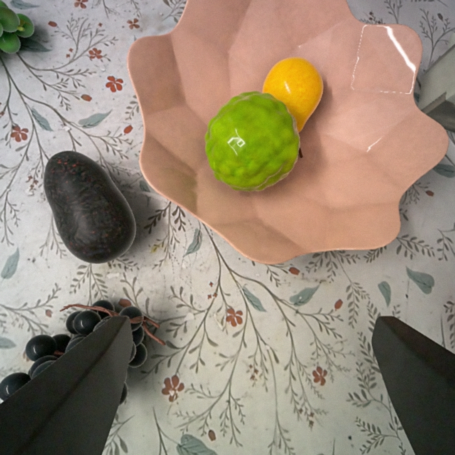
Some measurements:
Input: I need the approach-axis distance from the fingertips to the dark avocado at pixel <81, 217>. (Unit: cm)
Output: 13 cm.
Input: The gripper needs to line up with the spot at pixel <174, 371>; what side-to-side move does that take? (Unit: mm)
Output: 51 mm to the left.
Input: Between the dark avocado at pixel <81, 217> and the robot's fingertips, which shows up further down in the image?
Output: The robot's fingertips.
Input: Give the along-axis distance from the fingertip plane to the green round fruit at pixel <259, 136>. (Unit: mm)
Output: 160 mm.
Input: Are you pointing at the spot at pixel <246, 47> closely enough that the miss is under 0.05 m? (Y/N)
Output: N.
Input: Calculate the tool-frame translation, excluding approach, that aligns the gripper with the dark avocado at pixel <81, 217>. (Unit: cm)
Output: 11 cm to the left / 2 cm down.
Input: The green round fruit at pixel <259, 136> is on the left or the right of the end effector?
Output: Right.
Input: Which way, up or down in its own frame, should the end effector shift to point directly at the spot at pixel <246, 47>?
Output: Up.
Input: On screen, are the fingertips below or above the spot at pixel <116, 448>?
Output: Above.
